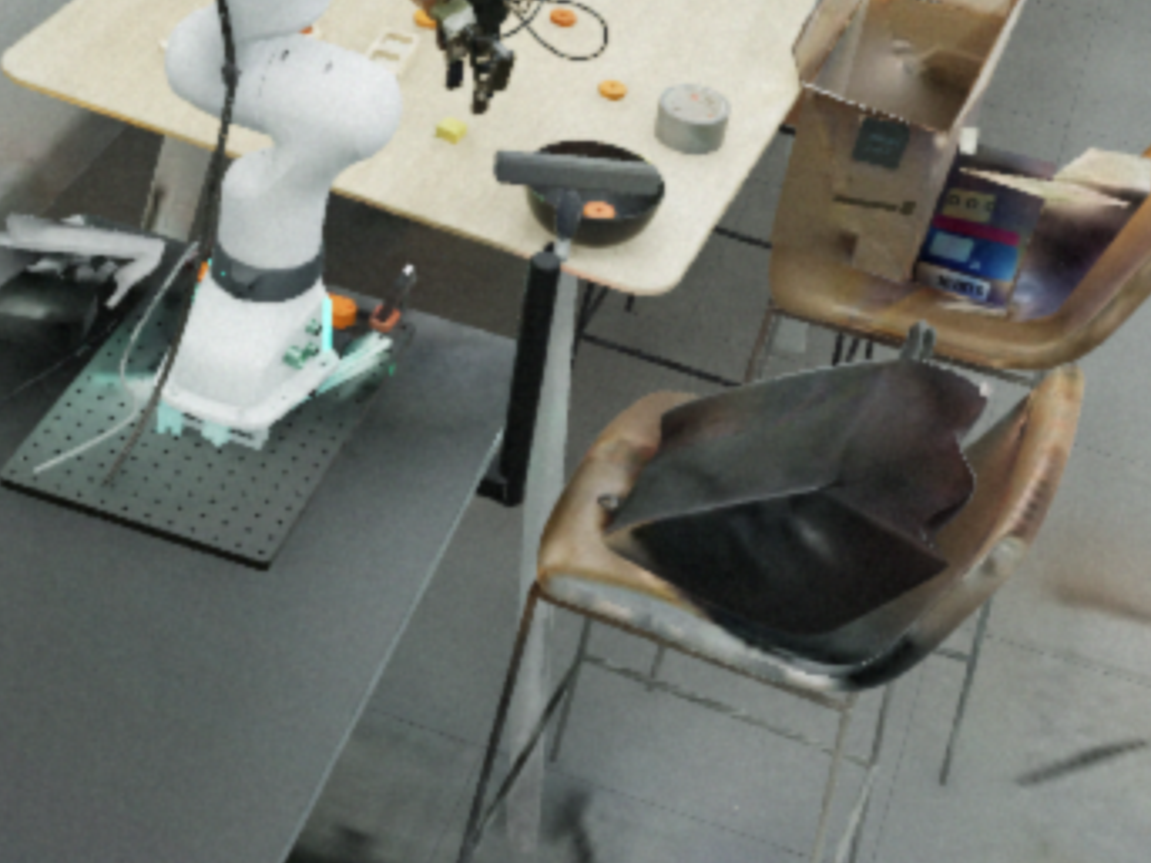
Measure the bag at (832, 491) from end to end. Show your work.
Actual size ≈ 39.8 cm
Edges: (630, 560), (959, 448)
Size in pixels = √((959 - 630)² + (560 - 448)²) = 348 px
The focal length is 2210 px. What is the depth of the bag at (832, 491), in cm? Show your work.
Distance from the camera = focal length × actual size / size in pixels = 2210 × 39.8 / 348 = 252.8 cm
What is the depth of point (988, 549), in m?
2.351
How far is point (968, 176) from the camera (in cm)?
300.2
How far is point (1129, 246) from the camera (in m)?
3.072
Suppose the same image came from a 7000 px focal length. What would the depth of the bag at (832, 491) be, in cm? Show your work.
Distance from the camera = focal length × actual size / size in pixels = 7000 × 39.8 / 348 = 800.6 cm
